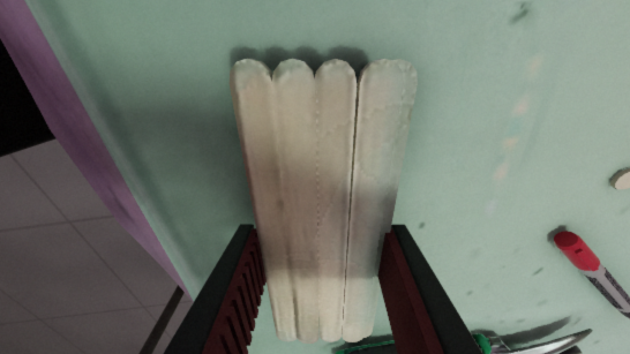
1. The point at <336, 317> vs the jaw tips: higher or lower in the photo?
In the photo, the point at <336, 317> appears lower than the jaw tips.
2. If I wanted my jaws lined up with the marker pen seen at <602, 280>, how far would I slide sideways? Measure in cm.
Close to 15.2 centimetres right.
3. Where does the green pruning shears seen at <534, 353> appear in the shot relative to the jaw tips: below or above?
The green pruning shears seen at <534, 353> appears below the jaw tips in the shot.
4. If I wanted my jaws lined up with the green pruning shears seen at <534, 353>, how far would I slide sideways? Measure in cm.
Close to 14.9 centimetres right.
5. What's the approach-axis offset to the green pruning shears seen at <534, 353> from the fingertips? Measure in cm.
2.1 centimetres forward.
